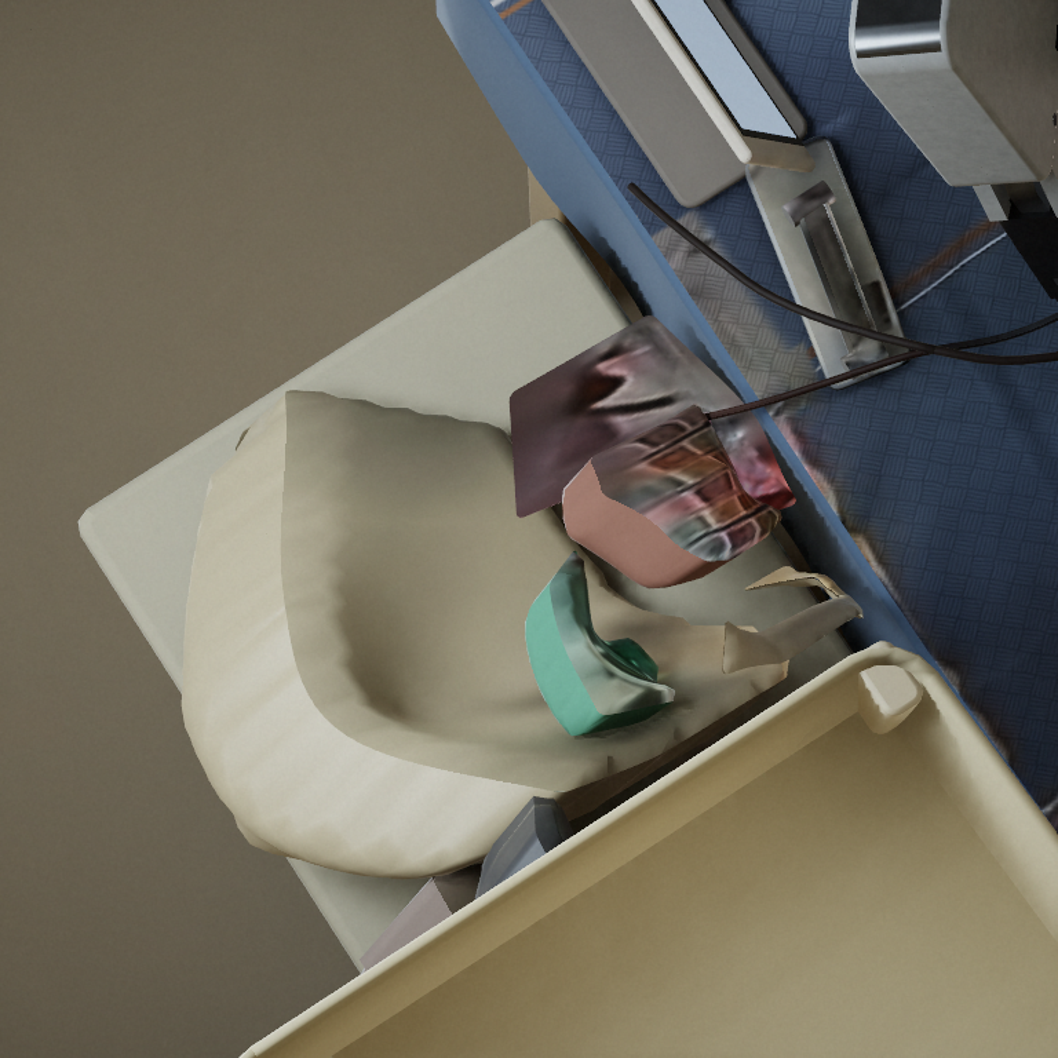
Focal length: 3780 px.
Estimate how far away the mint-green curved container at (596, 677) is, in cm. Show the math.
Actual span ≈ 7.3 cm
Edge pixels: (538, 596), (630, 725)
Apparent span = √((630 - 538)² + (725 - 596)²) = 158 px
Distance from the camera = focal length · actual span / apparent span = 3780 · 7.3 / 158 = 174.6 cm
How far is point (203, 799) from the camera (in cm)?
250.8
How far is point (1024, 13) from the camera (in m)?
1.460
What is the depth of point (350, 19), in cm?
259.2
